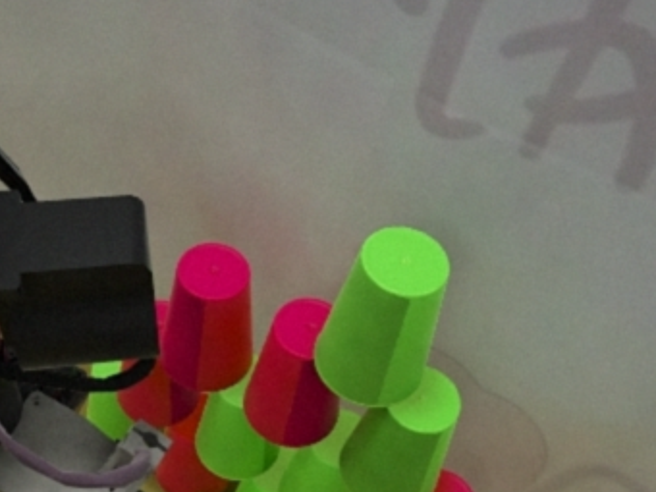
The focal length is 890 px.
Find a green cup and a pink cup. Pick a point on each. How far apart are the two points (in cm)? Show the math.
Green cup: at (402, 294), depth ~ 40.0 cm
Pink cup: at (290, 410), depth ~ 51.2 cm
Offset in the image plane ~ 7.7 cm
Depth offset = 51.2 - 40.0 = 11.2 cm
Straight-line distance = sqrt(offset in the image plane**2 + depth offset**2) = sqrt(7.7**2 + 11.2**2) = 13.6 cm
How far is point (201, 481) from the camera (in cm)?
67.0
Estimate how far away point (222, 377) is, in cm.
54.7
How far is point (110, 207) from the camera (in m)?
0.354
